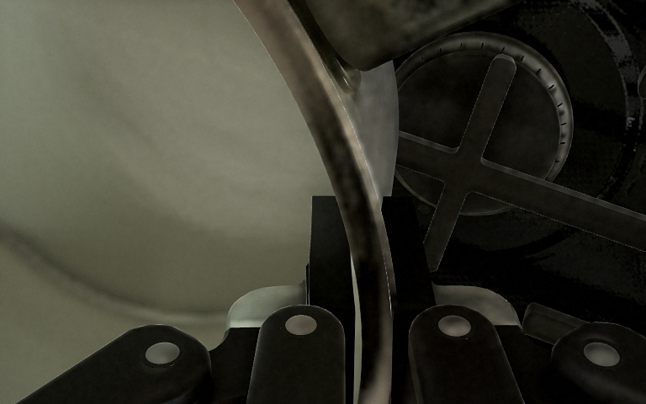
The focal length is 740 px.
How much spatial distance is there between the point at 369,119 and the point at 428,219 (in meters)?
0.219

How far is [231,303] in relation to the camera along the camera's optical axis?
242 millimetres

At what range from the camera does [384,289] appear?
0.106 metres

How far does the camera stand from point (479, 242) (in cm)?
34.7

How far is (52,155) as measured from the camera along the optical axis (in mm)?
233

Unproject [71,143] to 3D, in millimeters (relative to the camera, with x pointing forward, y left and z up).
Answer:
(229, 78, 18)

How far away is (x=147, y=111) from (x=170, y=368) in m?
0.137

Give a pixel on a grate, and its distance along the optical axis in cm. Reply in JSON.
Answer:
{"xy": [448, 165], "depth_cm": 26.7}

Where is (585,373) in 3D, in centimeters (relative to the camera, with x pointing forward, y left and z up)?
(9.2, -3.3, -2.1)

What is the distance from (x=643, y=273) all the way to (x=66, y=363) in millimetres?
250

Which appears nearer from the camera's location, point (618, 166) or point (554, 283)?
point (618, 166)

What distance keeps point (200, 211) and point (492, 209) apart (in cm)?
13.6

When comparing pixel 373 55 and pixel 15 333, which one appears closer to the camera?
pixel 373 55

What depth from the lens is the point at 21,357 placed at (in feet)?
0.754

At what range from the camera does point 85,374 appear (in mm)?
91

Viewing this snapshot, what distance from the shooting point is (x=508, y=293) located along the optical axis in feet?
1.176

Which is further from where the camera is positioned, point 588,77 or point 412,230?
point 588,77

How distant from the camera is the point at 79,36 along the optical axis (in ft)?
0.692
